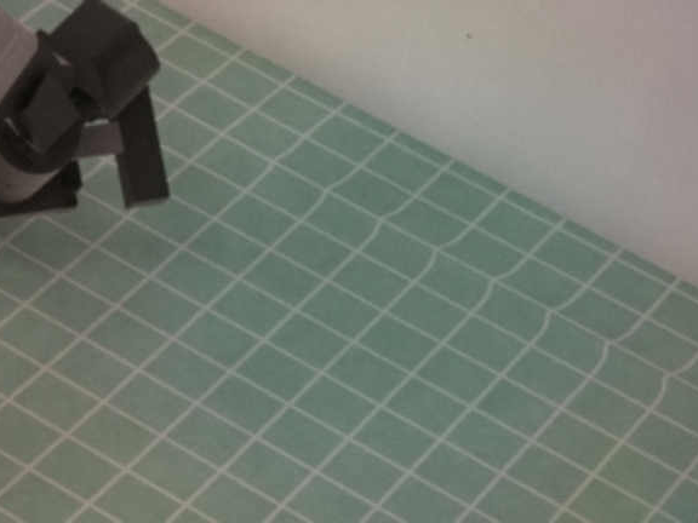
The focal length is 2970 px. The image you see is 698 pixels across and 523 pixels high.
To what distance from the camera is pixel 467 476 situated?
1935mm

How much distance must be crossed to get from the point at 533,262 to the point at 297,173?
18.2cm

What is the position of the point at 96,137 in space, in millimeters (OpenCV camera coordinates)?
(-165, -81, 1945)

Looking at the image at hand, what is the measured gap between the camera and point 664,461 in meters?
1.97

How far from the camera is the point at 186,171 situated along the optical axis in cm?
211.7

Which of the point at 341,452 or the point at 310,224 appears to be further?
the point at 310,224

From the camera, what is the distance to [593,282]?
208.7cm

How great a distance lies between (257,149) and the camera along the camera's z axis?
214.2 cm

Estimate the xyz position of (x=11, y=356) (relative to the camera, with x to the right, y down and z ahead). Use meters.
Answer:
(-0.223, 0.063, 1.961)

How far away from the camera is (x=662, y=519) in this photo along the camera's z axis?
1929 mm

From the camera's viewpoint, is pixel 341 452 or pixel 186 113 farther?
pixel 186 113

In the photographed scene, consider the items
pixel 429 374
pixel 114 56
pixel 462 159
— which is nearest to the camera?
pixel 114 56

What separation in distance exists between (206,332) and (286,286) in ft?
0.24

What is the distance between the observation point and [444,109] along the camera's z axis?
214.5 centimetres

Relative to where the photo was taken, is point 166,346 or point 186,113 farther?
point 186,113

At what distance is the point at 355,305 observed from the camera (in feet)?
6.69

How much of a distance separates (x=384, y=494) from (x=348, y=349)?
0.434ft

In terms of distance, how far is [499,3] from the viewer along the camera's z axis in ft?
6.76

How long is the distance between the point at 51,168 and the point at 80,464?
0.632 ft

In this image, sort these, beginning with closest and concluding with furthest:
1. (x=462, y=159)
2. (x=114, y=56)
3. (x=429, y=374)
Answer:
(x=114, y=56) < (x=429, y=374) < (x=462, y=159)

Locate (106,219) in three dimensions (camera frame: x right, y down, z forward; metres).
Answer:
(-0.169, -0.029, 2.070)

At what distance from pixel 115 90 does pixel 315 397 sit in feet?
0.83

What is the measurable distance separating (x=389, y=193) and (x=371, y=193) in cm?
1.3
